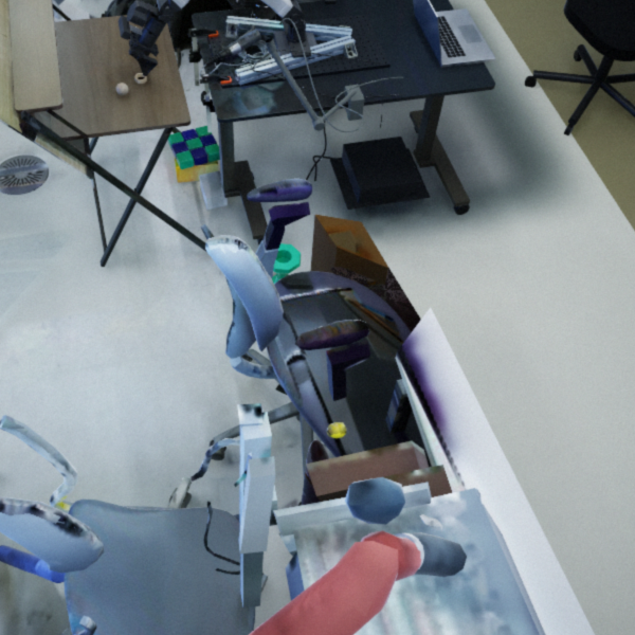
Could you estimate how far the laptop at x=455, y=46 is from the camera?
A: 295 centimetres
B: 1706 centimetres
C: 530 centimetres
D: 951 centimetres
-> A
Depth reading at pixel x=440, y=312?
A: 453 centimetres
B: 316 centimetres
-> B
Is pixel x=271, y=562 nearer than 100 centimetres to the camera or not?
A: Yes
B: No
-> B
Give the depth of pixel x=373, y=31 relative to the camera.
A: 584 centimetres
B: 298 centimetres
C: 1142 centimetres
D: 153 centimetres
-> B
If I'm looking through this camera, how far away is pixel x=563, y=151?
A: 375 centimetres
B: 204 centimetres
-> A
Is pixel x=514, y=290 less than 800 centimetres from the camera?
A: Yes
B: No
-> A
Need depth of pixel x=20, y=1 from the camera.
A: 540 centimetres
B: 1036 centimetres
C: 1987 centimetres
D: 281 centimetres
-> D
